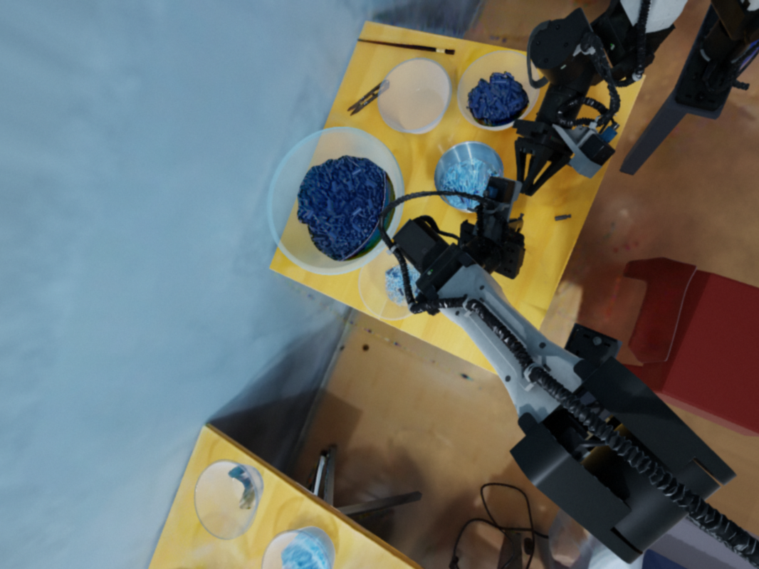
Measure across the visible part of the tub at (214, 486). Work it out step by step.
Physical span ≈ 15.7 cm
Opposite edges: (215, 536), (237, 462)
Apparent span = √((237 - 215)² + (536 - 462)²) = 77 px
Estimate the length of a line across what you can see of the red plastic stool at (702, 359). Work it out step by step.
Physical span ≈ 32.2 cm
Opposite edges: (685, 410), (730, 278)
Apparent span = √((730 - 685)² + (410 - 278)²) = 139 px
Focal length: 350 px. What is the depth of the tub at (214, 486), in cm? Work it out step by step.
Depth = focal length · physical span / apparent span = 350 · 15.7 / 77 = 71.4 cm
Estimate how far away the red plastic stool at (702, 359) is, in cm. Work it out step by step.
Depth = focal length · physical span / apparent span = 350 · 32.2 / 139 = 81.1 cm
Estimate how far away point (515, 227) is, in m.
0.526
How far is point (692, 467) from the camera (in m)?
0.220
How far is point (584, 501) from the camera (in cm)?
21.8
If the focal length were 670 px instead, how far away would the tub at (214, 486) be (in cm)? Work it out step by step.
Depth = focal length · physical span / apparent span = 670 · 15.7 / 77 = 136.6 cm
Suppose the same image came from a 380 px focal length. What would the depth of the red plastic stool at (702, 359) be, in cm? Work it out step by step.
Depth = focal length · physical span / apparent span = 380 · 32.2 / 139 = 88.0 cm
